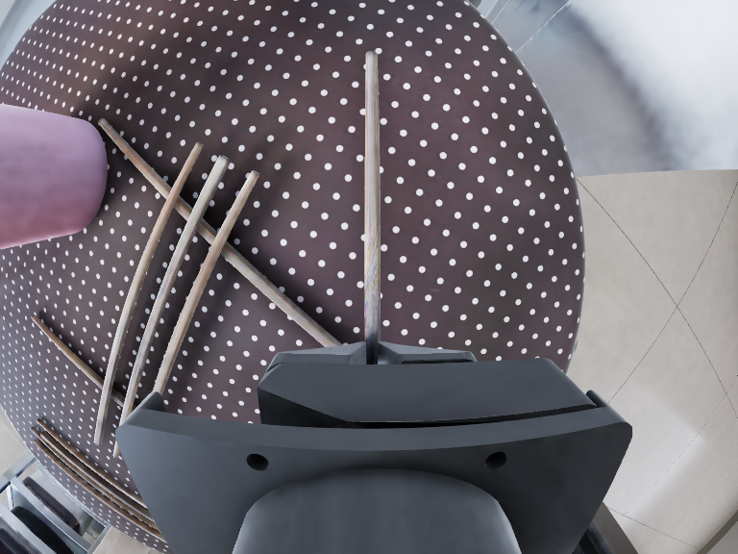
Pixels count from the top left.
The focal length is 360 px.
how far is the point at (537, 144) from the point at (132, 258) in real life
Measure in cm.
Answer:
25.7 cm
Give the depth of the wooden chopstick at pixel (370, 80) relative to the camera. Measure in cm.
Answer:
12.5 cm
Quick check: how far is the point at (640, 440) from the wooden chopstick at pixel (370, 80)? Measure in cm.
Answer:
166.1 cm
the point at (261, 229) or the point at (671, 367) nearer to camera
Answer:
the point at (261, 229)
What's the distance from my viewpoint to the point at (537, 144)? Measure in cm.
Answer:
17.7 cm
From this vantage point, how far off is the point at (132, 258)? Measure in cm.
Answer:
19.3 cm
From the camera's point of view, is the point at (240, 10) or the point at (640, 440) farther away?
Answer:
the point at (640, 440)
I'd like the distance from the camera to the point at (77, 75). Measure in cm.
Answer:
16.4 cm
